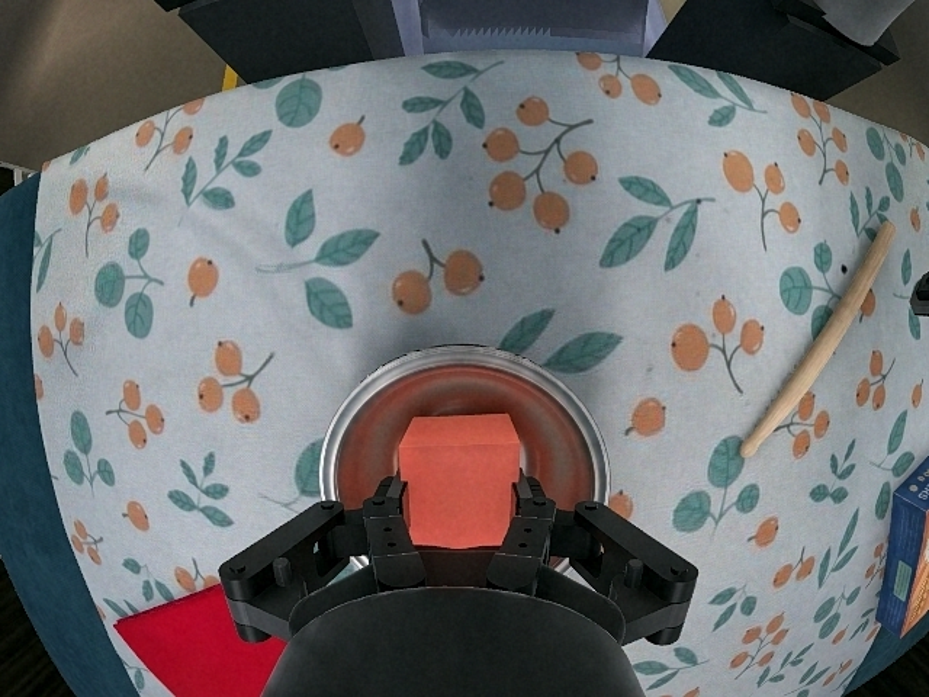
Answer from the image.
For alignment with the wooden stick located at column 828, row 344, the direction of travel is right.
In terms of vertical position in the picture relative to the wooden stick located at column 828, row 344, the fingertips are further down.
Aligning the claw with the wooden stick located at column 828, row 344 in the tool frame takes 9.7 inches right and 2.6 inches up.
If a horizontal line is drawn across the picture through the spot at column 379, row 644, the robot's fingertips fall above it.
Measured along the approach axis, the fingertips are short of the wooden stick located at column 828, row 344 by 1.1 inches.
